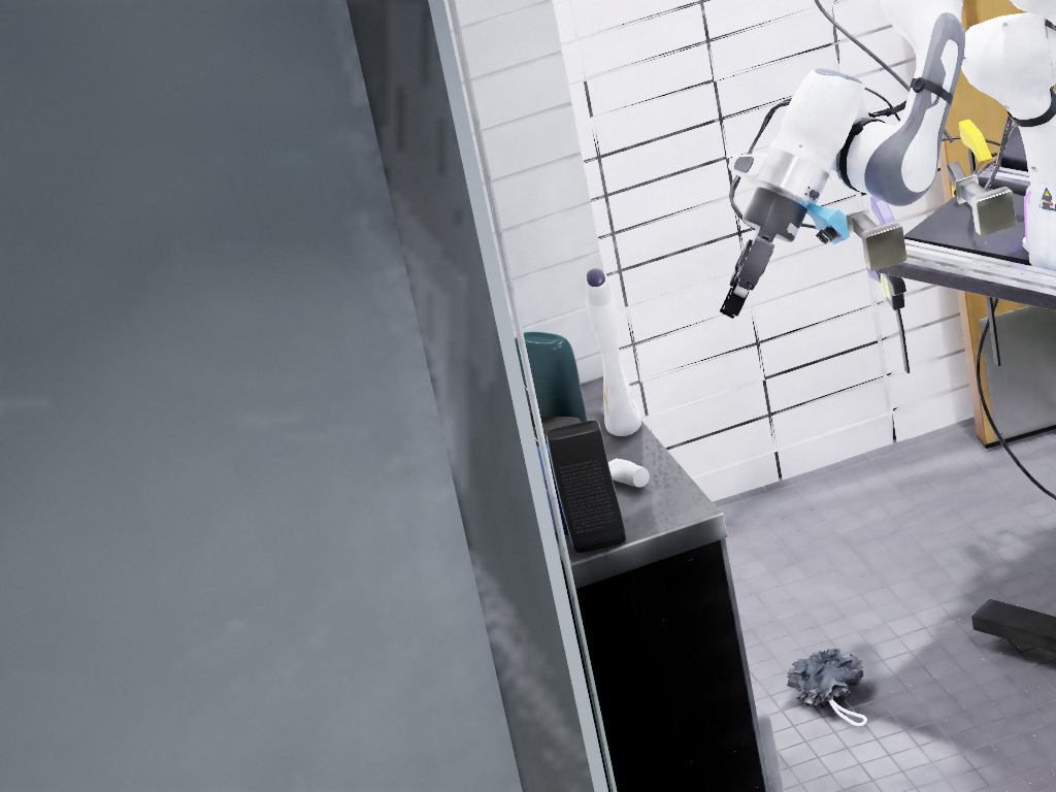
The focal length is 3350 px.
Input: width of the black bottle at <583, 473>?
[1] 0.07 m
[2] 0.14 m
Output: [1] 0.07 m
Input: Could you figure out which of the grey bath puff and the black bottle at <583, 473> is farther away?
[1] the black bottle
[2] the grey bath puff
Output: [2] the grey bath puff
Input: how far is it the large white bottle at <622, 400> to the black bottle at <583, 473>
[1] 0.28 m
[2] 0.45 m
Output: [1] 0.28 m
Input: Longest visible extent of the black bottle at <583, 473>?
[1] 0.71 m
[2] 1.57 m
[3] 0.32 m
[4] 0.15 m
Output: [4] 0.15 m
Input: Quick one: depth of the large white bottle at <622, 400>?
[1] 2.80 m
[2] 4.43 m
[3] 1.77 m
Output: [2] 4.43 m
